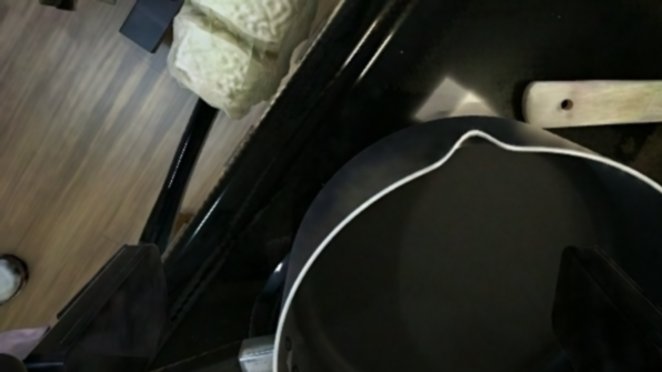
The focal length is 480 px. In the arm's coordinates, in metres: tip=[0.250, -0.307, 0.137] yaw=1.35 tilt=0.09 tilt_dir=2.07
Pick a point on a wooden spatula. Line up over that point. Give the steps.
Wooden spatula: pixel (627, 100)
Spot straight below the gripper: (335, 132)
Offset right in the picture ≈ 0.169 m
Offset up in the picture ≈ 0.017 m
Picture right, in the arm's axes = (cos(yaw), sin(yaw)) = (cos(1.35), sin(1.35)) = (0.219, 0.976)
Picture up, in the arm's axes = (-sin(yaw), cos(yaw)) = (-0.976, 0.219)
Move = offset right × picture right + offset up × picture up = 0.169 × (0.219, 0.976) + 0.017 × (-0.976, 0.219) = (0.020, 0.169) m
Goal = tip + move = (0.250, -0.307) + (0.020, 0.169) = (0.270, -0.138) m
Length of the move = √(0.020² + 0.169²) = 0.170 m
Lined up before the move (within 0.02 m)? 0.170 ≥ 0.02, so no
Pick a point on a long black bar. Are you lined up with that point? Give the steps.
Long black bar: pixel (168, 194)
Spot straight below the gripper: (335, 132)
Offset right in the picture ≈ -0.127 m
Offset up in the picture ≈ -0.060 m
Picture right, in the arm's axes = (cos(yaw), sin(yaw)) = (cos(1.35), sin(1.35)) = (0.219, 0.976)
Picture up, in the arm's axes = (-sin(yaw), cos(yaw)) = (-0.976, 0.219)
Move = offset right × picture right + offset up × picture up = -0.127 × (0.219, 0.976) + (-0.060) × (-0.976, 0.219) = (0.031, -0.137) m
Goal = tip + move = (0.250, -0.307) + (0.031, -0.137) = (0.281, -0.444) m
Length of the move = √(0.031² + (-0.137)²) = 0.140 m
Lined up (within 0.02 m)? 0.140 ≥ 0.02, so no
